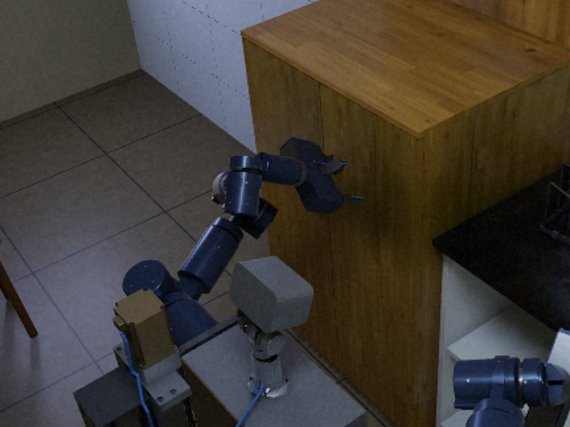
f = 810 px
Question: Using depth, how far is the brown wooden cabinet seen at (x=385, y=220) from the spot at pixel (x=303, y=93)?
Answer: Approx. 0.38 m.

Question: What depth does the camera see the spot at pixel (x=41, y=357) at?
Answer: Approx. 2.81 m.

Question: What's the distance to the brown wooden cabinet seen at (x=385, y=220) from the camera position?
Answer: Approx. 1.95 m.

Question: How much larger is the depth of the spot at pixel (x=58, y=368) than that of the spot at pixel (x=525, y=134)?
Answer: Approx. 0.84 m.

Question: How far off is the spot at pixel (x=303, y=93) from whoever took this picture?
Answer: Approx. 2.03 m.

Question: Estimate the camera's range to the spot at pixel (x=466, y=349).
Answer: Approx. 2.12 m.

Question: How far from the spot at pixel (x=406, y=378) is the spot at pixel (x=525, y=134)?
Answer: Approx. 0.74 m.

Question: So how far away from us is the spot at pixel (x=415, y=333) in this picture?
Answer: Approx. 2.06 m.

